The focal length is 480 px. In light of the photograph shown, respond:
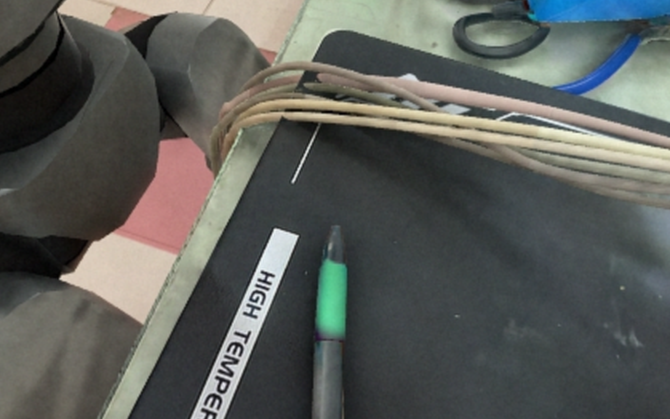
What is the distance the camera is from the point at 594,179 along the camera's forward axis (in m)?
0.14

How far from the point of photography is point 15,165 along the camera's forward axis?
0.782 feet

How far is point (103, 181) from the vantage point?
0.28 meters

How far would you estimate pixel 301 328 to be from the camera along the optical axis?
0.15 metres

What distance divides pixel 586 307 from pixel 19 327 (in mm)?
262

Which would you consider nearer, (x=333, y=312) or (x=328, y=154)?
(x=333, y=312)

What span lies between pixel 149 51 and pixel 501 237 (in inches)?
11.41

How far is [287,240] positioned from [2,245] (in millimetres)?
204

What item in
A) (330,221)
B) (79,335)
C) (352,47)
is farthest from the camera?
(79,335)

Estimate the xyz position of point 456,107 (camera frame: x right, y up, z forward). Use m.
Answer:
(0.051, 0.043, 0.200)

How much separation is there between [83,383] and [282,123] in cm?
19.2

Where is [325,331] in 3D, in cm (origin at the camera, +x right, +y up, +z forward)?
(-0.3, -3.6, 14.2)

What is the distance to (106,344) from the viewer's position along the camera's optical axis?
280 millimetres

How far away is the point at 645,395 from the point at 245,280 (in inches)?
5.14

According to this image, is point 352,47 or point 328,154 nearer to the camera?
point 328,154

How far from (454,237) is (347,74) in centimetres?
7.6

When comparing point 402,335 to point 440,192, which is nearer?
point 402,335

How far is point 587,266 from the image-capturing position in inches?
6.63

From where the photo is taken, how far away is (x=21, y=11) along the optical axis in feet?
0.61

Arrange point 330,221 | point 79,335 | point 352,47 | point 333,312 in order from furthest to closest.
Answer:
point 79,335
point 352,47
point 330,221
point 333,312

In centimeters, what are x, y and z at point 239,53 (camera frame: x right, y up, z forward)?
(-7.4, 12.1, 37.3)

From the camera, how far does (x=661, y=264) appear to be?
17.0cm

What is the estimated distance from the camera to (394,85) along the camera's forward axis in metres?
0.18
